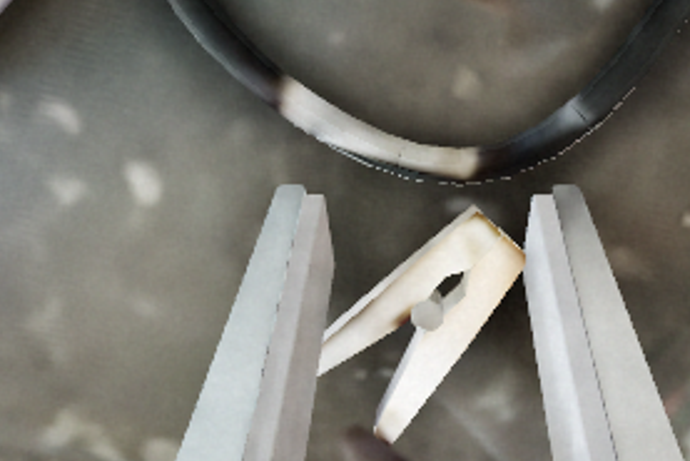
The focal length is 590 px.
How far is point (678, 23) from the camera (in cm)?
10.7
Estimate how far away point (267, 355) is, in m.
0.07
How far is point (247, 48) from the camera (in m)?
0.11
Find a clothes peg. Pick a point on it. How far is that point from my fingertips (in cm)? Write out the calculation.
Where the fingertips would meet: at (428, 230), depth ~ 9.8 cm
Clothes peg: at (447, 250), depth ~ 9.8 cm
Forward = object depth - fingertip depth = 9.8 - 9.8 = 0.0 cm
Right of the fingertips ~ 0.3 cm
Down from the fingertips ~ 0.3 cm
Total distance = sqrt(forward**2 + right**2 + down**2) = sqrt(0.0**2 + 0.3**2 + 0.3**2) = 0.4 cm
